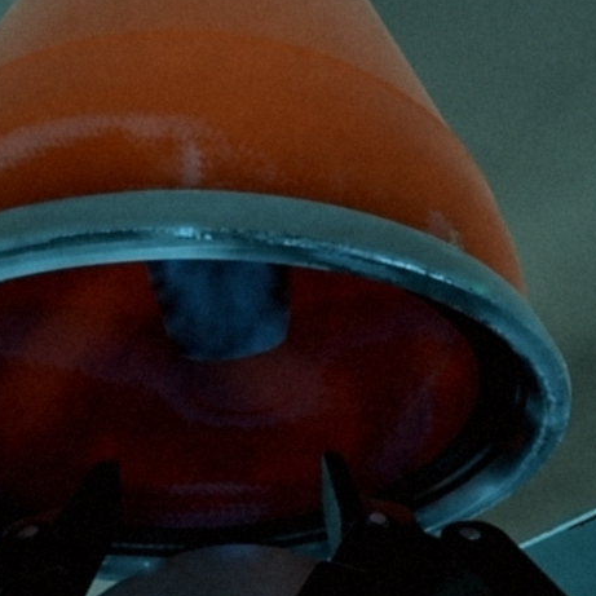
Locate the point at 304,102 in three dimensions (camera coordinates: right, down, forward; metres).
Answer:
(0.001, -0.032, 0.080)

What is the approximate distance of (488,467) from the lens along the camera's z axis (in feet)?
0.459

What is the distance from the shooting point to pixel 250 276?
0.650 feet

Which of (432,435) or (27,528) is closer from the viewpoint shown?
(27,528)

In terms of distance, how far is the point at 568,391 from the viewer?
0.097m

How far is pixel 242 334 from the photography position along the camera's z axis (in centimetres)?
20.5

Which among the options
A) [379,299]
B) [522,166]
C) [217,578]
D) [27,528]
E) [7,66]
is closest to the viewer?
[7,66]

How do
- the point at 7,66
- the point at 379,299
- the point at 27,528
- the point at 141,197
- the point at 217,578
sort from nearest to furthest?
the point at 141,197 < the point at 7,66 < the point at 27,528 < the point at 217,578 < the point at 379,299

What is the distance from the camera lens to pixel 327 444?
20.7cm

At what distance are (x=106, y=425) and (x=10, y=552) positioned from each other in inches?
4.18

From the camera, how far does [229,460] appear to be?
213mm

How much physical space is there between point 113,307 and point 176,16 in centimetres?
17.6

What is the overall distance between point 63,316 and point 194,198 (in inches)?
7.15

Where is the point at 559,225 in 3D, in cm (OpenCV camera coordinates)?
(17.1, -4.8, 33.9)

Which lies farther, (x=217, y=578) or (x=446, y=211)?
(x=217, y=578)

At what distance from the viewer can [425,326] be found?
0.192 m

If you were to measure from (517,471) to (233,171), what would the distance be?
10.6cm

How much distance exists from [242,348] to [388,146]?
138 millimetres

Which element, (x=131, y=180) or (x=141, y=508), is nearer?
(x=131, y=180)

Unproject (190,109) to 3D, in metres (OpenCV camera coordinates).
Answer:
(-0.016, -0.028, 0.074)

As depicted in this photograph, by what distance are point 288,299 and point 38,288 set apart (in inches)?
4.36

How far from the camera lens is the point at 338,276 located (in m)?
0.255

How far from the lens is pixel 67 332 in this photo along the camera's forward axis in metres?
0.214
